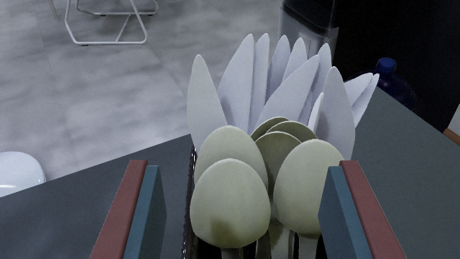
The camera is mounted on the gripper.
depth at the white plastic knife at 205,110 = 191 mm.
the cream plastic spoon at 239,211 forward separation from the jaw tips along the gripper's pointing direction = 27 mm.
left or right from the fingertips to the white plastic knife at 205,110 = Left.
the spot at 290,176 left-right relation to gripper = Right.
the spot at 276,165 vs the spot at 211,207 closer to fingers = The spot at 211,207.
